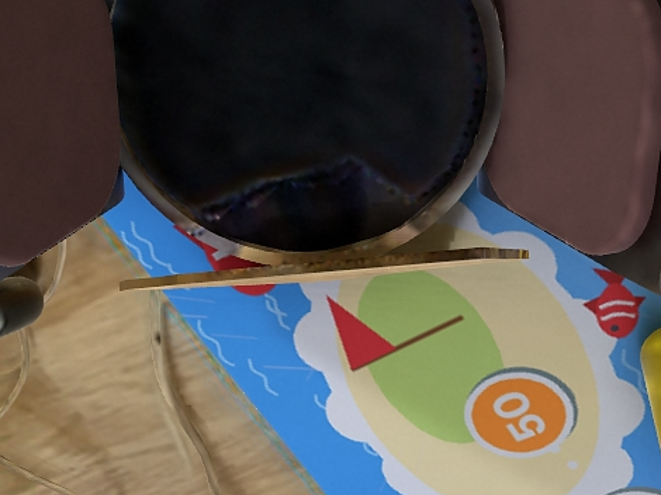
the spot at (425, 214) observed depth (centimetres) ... 14.1
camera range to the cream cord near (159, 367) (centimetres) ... 56.4
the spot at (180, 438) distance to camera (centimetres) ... 59.2
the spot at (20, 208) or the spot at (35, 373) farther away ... spot at (35, 373)
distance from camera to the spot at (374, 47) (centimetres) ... 13.4
